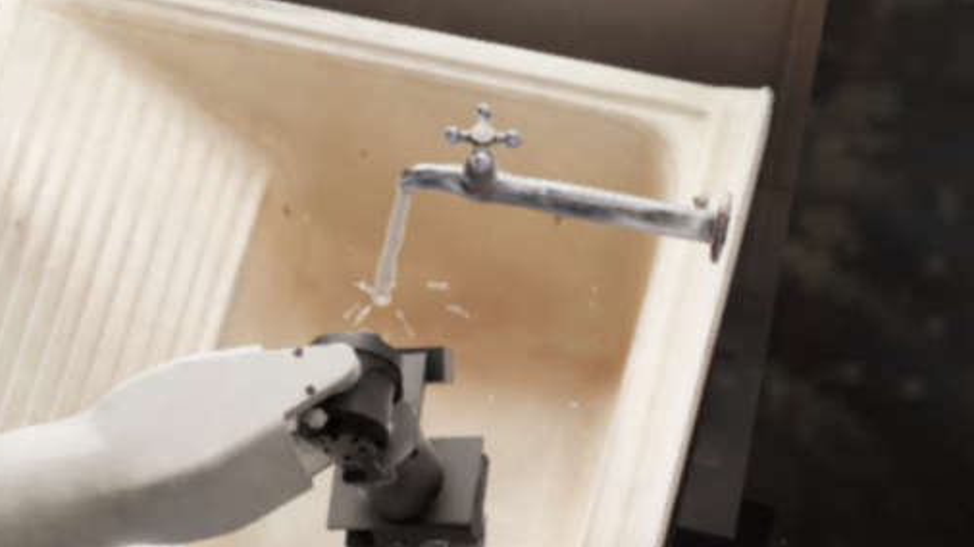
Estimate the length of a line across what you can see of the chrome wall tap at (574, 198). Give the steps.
Real span ~ 22.1 cm
Opposite edges: (410, 165), (727, 229)
Span in pixels = sqrt((727 - 410)**2 + (229 - 165)**2) = 323 px
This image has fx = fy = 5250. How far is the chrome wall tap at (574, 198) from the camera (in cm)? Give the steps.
Depth = focal length * real span / span in pixels = 5250 * 22.1 / 323 = 359.2 cm
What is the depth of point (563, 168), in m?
3.951
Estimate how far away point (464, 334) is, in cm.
410.5
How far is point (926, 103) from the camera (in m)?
4.115
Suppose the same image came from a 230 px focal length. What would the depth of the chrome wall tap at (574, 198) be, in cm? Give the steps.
Depth = focal length * real span / span in pixels = 230 * 22.1 / 323 = 15.7 cm
